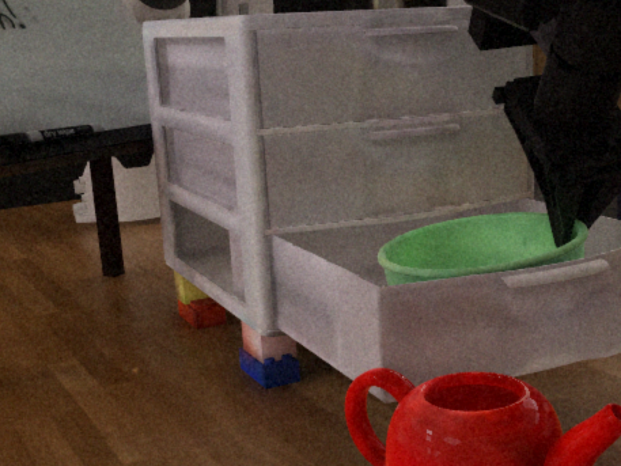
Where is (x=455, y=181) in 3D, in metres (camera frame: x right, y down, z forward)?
(0.124, -0.044, 0.828)

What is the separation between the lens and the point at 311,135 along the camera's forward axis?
771mm

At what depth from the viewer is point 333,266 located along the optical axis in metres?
0.675

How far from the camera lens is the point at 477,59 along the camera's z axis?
0.816 m

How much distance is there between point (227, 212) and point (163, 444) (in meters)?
0.207

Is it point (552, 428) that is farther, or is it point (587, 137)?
point (587, 137)

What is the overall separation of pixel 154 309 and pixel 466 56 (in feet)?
1.586

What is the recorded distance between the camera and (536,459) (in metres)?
0.521

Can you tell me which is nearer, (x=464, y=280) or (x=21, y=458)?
(x=464, y=280)

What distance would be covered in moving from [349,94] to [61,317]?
0.491 m

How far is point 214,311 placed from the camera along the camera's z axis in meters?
1.020

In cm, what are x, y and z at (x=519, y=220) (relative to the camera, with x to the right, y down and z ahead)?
(16.8, -1.0, 77.4)

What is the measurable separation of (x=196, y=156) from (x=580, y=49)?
1.387ft

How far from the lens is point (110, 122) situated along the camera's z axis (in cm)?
107.1

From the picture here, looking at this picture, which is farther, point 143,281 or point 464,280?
point 143,281

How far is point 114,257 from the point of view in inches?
49.63

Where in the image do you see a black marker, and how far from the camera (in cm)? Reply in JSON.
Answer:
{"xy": [74, 132], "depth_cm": 97.7}

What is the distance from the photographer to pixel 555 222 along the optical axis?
2.416 feet
